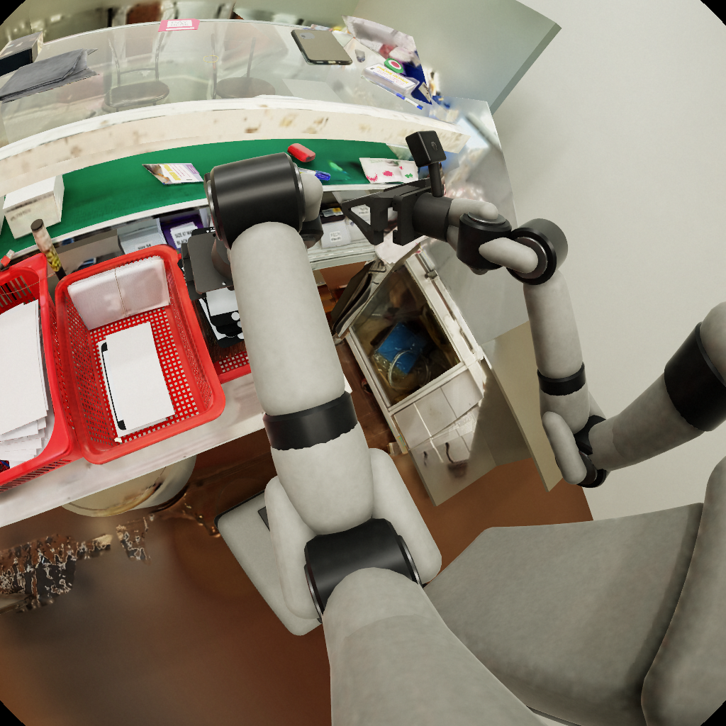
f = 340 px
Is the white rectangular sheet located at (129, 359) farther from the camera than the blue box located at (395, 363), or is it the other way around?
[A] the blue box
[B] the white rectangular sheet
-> A
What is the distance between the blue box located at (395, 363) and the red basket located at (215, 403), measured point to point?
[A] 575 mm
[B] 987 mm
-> B
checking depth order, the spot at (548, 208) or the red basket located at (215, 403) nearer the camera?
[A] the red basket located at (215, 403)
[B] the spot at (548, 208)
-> A
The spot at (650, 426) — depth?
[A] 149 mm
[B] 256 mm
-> B
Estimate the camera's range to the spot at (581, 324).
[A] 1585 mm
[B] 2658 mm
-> A
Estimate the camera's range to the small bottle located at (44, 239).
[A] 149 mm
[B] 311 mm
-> B
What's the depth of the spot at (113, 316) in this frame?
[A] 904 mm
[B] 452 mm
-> B
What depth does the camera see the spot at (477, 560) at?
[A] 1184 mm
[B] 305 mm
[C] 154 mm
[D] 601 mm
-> B
